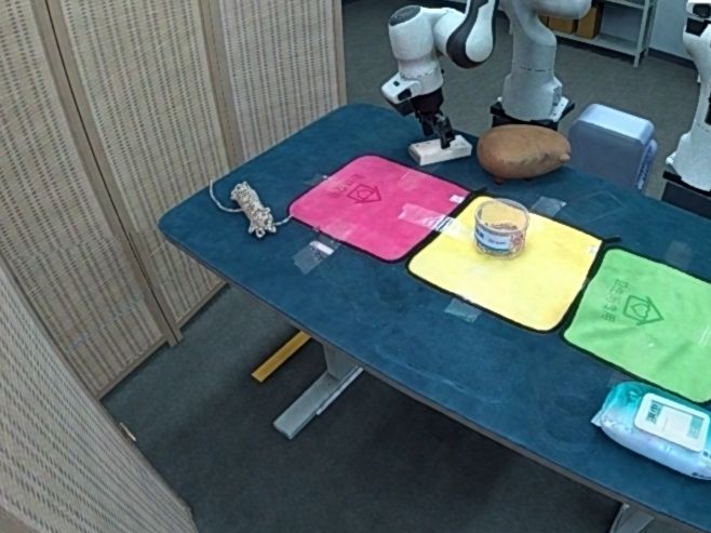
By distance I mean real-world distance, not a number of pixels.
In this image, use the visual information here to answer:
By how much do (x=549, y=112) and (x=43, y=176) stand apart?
52.54 inches

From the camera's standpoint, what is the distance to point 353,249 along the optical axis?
936mm

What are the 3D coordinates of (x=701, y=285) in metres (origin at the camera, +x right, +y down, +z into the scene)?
(0.627, 0.047, 0.787)

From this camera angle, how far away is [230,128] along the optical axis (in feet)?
5.56

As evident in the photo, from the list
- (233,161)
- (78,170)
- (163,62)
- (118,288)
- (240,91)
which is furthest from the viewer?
(233,161)

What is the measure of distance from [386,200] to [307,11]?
965 millimetres

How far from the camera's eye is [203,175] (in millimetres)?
1670

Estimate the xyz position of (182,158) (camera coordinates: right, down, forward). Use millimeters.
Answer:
(-559, -334, 1555)

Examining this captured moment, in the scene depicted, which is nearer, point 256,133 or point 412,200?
point 412,200

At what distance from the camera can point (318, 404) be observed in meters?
1.56

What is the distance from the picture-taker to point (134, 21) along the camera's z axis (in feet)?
3.93

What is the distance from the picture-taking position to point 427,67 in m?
0.99

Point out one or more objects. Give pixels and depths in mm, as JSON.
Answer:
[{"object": "clear jar", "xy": [505, 247], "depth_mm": 862}, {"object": "brown plush toy", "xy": [515, 161], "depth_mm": 992}, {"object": "yellow towel", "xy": [522, 303], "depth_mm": 806}, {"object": "green towel", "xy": [646, 341], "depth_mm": 718}, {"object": "pink towel", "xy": [385, 201], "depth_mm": 1037}, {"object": "white box", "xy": [429, 156], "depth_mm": 1124}]

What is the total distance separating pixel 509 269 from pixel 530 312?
0.342ft

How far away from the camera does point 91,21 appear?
1083mm

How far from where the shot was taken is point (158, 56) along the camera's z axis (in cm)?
132.1

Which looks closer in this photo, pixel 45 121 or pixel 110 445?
pixel 110 445

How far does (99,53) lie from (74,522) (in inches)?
43.64
